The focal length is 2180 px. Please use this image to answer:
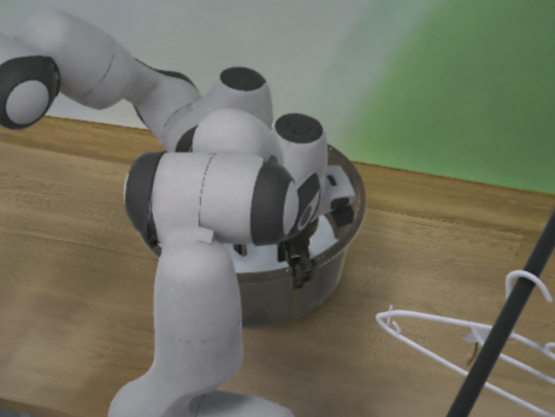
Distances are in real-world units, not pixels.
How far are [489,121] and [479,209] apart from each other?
0.502 ft

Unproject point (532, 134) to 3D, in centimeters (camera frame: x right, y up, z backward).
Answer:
(42.6, 12.4, -364.5)

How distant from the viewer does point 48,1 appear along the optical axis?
377.7 centimetres

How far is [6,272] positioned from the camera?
362.5 cm

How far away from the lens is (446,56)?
11.822 ft

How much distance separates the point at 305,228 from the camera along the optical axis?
3120 mm

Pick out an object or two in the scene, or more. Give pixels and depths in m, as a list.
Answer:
- white hanger [465,323]: 2.557 m

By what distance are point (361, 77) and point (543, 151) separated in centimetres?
32.9

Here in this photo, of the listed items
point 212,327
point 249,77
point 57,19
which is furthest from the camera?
point 249,77

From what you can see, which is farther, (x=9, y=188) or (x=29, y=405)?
(x=9, y=188)

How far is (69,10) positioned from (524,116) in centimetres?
80.8

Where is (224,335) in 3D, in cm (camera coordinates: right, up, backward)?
(-6.6, -15.7, -270.4)

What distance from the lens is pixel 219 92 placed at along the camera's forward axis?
3315 mm

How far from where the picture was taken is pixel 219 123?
2.769m

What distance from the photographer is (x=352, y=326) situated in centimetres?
349.3

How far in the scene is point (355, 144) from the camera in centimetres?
377.7

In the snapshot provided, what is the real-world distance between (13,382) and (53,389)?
0.067 meters

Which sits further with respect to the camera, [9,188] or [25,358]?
[9,188]
